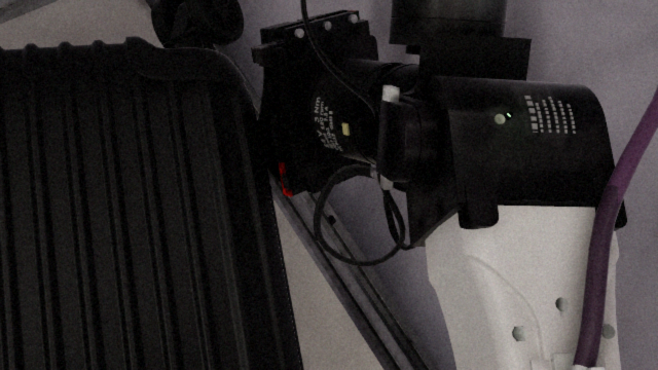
Figure out whether pixel <613, 276> or pixel <285, 321> is nearer the camera.
It's pixel <613, 276>.
Does pixel <88, 109> lie beyond 30 cm of the camera? Write 1 for yes and 0 for no.
1
How far is pixel <251, 338> located from pixel <88, 109> (centimeters)?
Somewhere around 16.3 cm.
Are the camera and pixel <428, 141> separated by more than 10 cm? Write 1 for yes and 0 for no.
1
Find the difference in distance from the camera, pixel <251, 338> versus pixel <605, 263>. Give it in centimeters.
By about 14.7 cm.
Estimate, in the real 3D scene, the distance from pixel <428, 141> to pixel <285, 321>. Give it in centimeters.
Looks like 17.7 cm.
